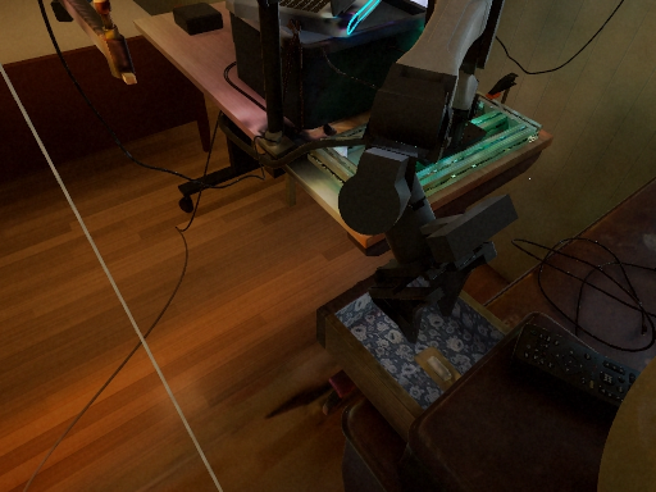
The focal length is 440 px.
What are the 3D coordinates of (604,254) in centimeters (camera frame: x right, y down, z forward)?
(48.1, 1.5, 76.1)

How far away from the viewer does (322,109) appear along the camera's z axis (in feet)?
3.33

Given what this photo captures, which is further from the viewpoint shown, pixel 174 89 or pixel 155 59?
pixel 174 89

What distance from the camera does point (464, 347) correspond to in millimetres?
587

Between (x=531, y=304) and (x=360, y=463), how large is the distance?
352mm

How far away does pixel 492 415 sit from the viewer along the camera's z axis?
433 millimetres

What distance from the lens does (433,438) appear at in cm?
41.6

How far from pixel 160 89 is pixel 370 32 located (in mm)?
1378

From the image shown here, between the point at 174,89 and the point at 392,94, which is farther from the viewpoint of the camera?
the point at 174,89

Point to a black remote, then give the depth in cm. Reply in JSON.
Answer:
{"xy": [551, 368], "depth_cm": 44.3}

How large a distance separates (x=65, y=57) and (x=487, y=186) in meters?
1.66

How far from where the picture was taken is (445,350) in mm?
584

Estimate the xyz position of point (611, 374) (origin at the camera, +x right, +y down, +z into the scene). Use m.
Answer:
(0.287, 0.130, 0.441)

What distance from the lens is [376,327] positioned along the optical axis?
60.8cm

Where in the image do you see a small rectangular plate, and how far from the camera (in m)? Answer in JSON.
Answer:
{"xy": [440, 369], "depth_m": 0.558}

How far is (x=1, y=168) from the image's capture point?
180.1 centimetres

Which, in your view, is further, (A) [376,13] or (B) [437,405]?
(A) [376,13]

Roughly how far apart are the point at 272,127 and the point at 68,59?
127.2cm

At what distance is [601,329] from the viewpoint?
654 millimetres
